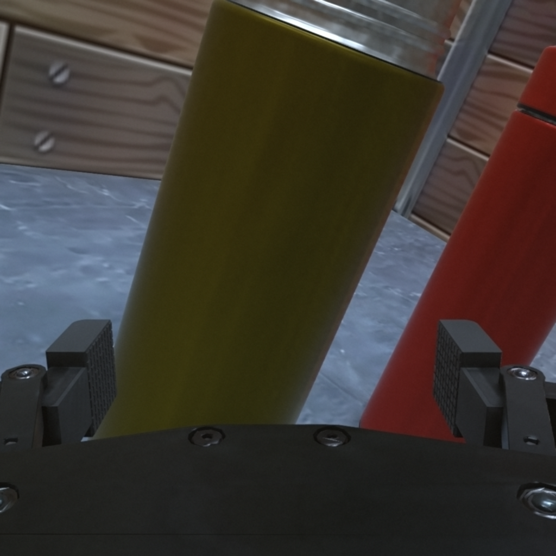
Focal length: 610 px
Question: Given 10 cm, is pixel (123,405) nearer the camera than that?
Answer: No

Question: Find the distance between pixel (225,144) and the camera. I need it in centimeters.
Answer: Roughly 14.7 cm

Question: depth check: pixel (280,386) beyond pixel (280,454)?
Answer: Yes

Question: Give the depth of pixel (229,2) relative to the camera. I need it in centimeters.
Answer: Roughly 14.4 cm

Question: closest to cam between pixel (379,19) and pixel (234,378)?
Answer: Pixel (379,19)

